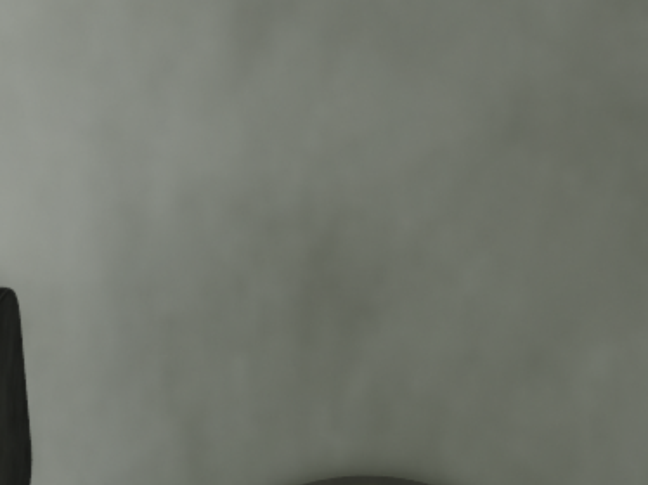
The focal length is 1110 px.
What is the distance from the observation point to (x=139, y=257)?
121mm

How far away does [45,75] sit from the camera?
100 millimetres

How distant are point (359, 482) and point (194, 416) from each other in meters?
0.034

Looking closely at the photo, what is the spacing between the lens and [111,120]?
0.109 metres

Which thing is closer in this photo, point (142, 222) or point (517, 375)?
point (142, 222)

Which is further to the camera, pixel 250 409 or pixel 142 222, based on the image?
pixel 250 409

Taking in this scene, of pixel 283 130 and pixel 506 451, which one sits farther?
pixel 506 451

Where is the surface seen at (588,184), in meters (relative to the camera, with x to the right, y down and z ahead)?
(0.028, -0.006, 0.118)

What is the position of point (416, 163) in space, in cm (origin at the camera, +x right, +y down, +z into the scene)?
(1.0, -0.9, 12.5)

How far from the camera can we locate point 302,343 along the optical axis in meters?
0.144

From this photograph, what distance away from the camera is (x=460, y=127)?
0.397 feet

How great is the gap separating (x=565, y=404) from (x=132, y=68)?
0.068 metres

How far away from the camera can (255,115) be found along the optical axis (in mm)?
119

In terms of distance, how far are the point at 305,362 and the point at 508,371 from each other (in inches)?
1.03

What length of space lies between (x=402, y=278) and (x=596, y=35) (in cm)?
4.2

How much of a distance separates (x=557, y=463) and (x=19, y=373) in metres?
0.073

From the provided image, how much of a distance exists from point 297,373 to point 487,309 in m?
0.027

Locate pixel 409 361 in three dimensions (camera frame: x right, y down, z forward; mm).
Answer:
(11, 16, 148)

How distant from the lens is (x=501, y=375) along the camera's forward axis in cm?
14.3

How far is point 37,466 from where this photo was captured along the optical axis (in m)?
0.115

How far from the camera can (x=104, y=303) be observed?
120 mm
